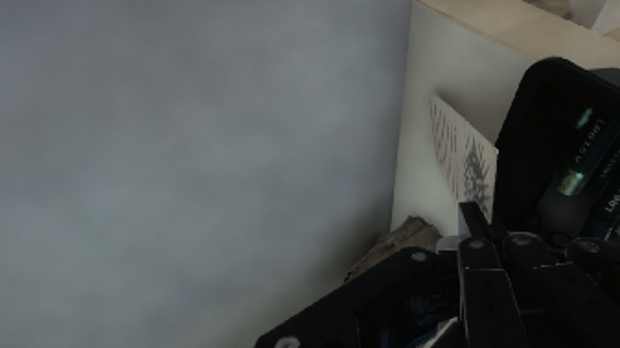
more distant: the point at (x=484, y=126) or the point at (x=105, y=17) - The point at (x=484, y=126)
more distant: the point at (x=168, y=249) or the point at (x=205, y=310) - The point at (x=205, y=310)
more distant: the point at (x=503, y=146) or the point at (x=124, y=319) - The point at (x=124, y=319)
the point at (x=199, y=308) depth value - 28.9 centimeters
3D distance between the point at (x=168, y=249) and the point at (x=199, y=308) - 6.2 centimeters
spatial distance the point at (x=105, y=17) to the point at (x=503, y=146) - 15.7 centimeters
